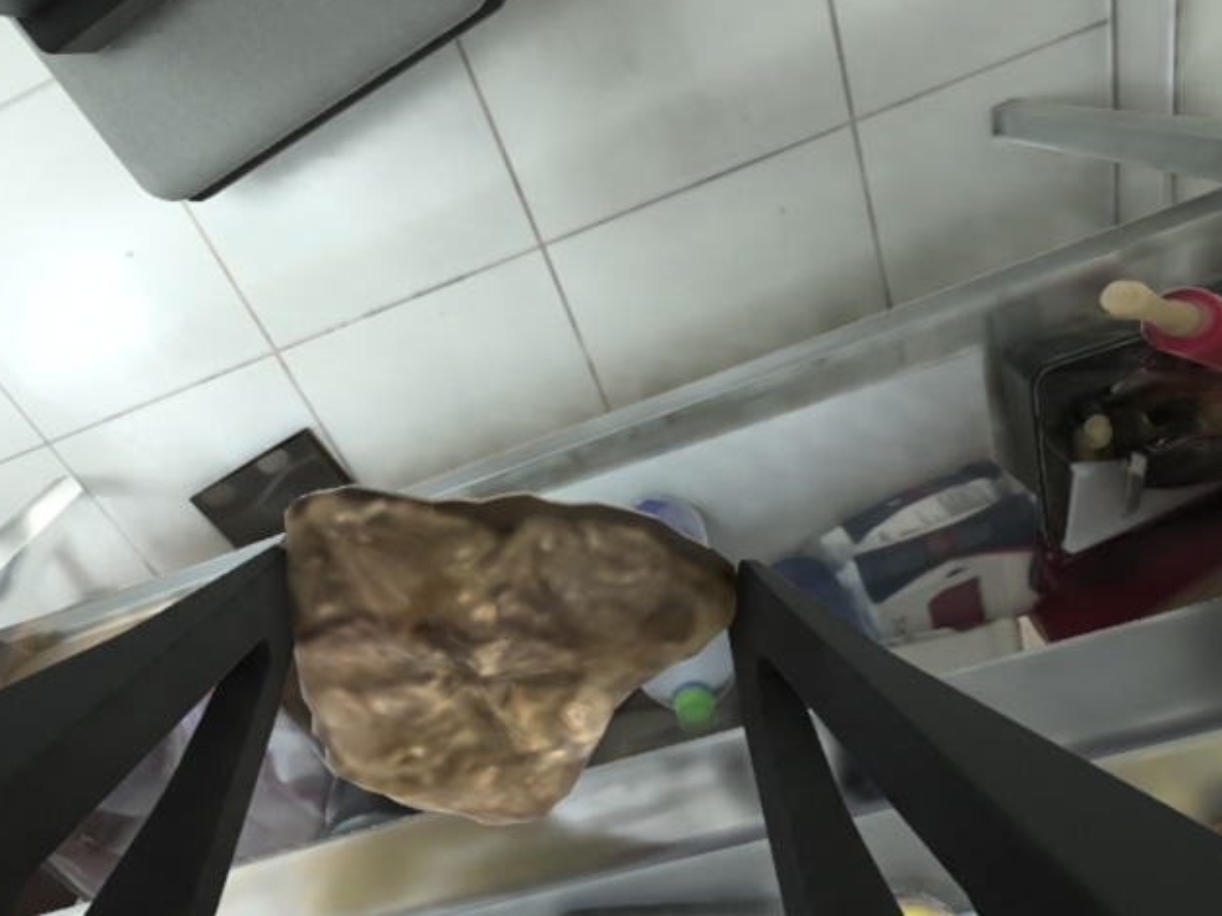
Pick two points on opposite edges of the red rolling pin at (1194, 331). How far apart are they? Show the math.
Real span ~ 5.0 cm
Edge pixels: (1185, 358), (1208, 291)
Apparent span = sqrt((1208 - 1185)**2 + (358 - 291)**2) = 71 px
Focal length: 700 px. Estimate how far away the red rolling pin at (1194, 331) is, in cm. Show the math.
Depth = focal length * real span / apparent span = 700 * 5.0 / 71 = 49.3 cm
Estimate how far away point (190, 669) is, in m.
0.078
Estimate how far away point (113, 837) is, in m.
0.696
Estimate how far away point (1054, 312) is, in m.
0.642
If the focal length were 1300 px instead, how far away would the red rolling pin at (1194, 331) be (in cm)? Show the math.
Depth = focal length * real span / apparent span = 1300 * 5.0 / 71 = 91.5 cm
